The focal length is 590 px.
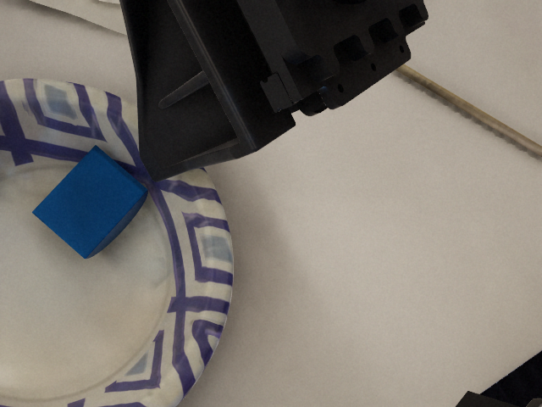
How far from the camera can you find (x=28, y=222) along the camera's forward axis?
0.253 metres

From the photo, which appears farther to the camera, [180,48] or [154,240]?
[154,240]

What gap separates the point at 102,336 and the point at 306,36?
0.162m

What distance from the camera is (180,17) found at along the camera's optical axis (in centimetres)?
14.9

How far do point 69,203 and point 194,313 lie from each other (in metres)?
0.071

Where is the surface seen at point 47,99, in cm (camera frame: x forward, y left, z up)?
(23.3, 8.9, 4.1)

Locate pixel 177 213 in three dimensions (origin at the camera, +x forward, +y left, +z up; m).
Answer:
(0.245, 0.039, -0.004)

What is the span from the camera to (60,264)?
25.0cm

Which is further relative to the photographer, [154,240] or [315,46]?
[154,240]

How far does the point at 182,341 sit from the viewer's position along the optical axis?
0.722ft

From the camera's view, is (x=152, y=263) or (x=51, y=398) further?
(x=152, y=263)

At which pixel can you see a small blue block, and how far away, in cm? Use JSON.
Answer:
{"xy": [80, 203], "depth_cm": 24.3}

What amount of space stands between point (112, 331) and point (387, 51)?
158 mm

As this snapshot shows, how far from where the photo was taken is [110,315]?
248 mm

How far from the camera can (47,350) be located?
240 mm

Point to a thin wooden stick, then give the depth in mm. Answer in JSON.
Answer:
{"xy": [426, 85], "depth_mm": 306}

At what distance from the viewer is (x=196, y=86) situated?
165mm

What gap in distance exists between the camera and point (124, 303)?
0.820 ft
